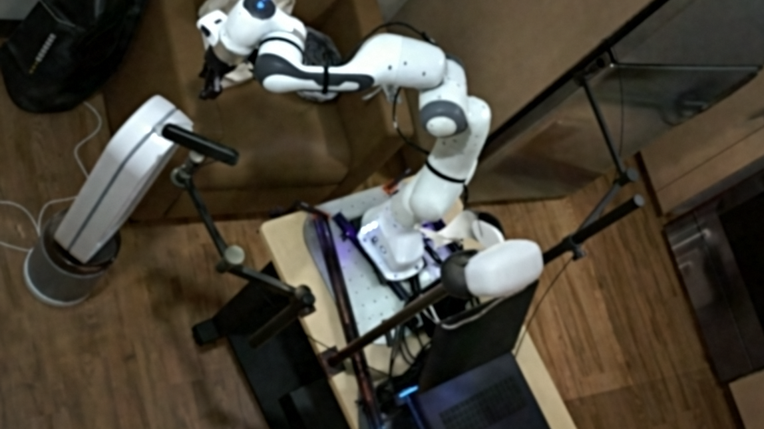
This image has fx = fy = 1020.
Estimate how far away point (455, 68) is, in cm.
238.0
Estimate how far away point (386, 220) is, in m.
2.796
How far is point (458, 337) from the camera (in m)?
2.621
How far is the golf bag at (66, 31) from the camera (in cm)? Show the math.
Real size ≈ 31.1 cm
Edge pixels: (34, 6), (116, 71)
Size in the image = √((116 - 34)² + (71 - 6)²) = 105 px
Depth = focal length · real size / size in the image = 1020 · 31.1 / 105 = 302.1 cm
